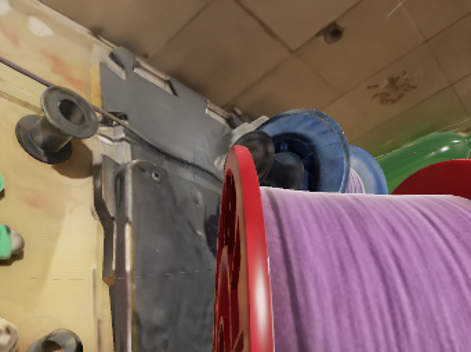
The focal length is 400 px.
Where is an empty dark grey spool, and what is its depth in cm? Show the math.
Pixel: (65, 106)
Endpoints: (31, 156), (82, 96)
Size in pixels = √((82 − 31)² + (156 − 96)²) = 79 px
True size ≈ 7.4 cm
Depth = focal length × true size ÷ size in pixels = 400 × 7.4 ÷ 79 = 37.5 cm
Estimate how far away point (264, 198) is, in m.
0.14
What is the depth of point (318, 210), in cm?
13.5
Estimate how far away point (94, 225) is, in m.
0.40
